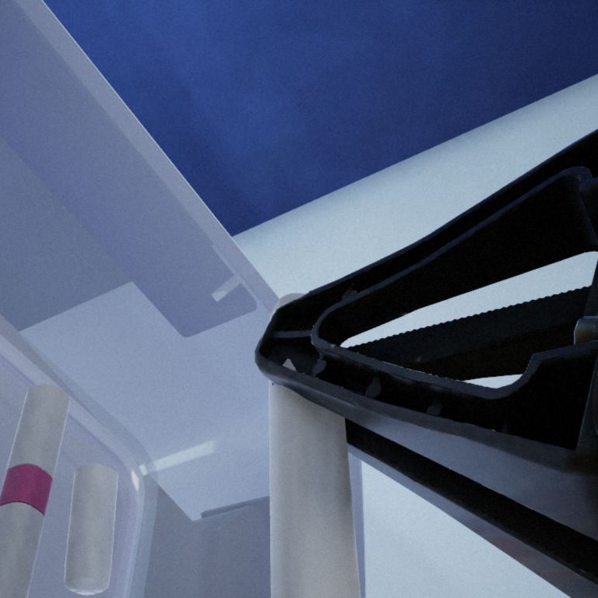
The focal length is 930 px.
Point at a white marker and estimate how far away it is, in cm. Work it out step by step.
Pixel: (314, 514)
Endpoints: (270, 519), (353, 519)
Size in pixels = 353 - 270 = 83 px
True size: about 1.3 cm
Distance = focal length * true size / size in pixels = 930 * 1.3 / 83 = 14.6 cm
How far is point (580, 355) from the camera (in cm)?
11.1
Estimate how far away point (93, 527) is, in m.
0.28
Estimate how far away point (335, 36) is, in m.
0.31
